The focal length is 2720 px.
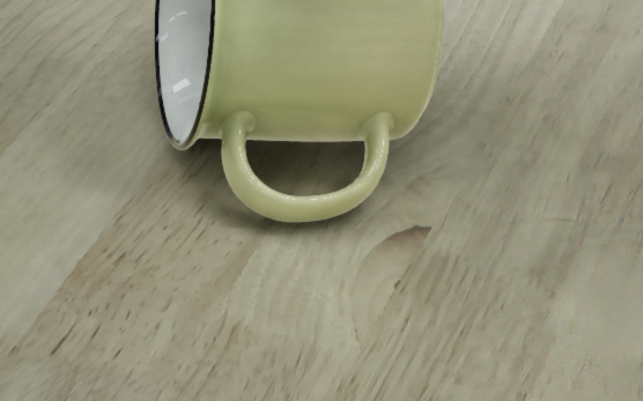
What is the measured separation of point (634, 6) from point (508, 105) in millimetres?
101

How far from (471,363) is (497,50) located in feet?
0.661

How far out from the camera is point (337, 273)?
93.1 cm

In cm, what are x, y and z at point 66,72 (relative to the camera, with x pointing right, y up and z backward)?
(-9.6, 4.8, -101.8)

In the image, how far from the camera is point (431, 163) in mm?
992

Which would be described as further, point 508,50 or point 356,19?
point 508,50

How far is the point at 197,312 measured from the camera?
905mm

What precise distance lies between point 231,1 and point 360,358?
0.433ft

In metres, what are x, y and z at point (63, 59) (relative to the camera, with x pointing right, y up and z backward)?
(-0.098, 0.053, -1.025)

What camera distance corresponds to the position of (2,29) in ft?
3.407

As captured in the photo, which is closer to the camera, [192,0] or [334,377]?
[334,377]

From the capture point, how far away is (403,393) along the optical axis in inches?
34.66

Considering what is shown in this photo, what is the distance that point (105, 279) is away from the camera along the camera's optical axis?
3.001 ft

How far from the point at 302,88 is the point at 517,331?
0.373ft

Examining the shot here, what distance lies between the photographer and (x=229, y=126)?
0.947 m

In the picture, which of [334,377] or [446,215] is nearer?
[334,377]

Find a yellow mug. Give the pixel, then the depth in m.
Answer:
(223, 66), 0.931 m

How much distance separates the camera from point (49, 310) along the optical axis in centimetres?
89.7
